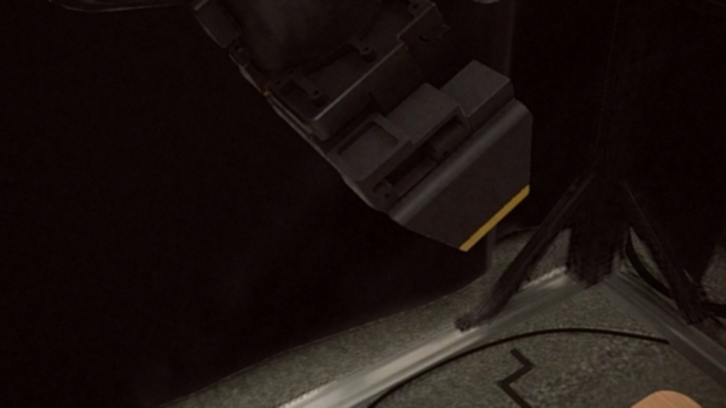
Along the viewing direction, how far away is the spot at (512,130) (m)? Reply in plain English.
The range from the camera to the spot at (512,130) is 0.236 m.
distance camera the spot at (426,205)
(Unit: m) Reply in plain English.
The distance from the camera to the spot at (426,205) is 0.233 m.
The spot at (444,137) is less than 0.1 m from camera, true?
Nope.
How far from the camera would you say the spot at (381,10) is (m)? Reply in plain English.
The z-distance from the camera to the spot at (381,10) is 0.247 m.
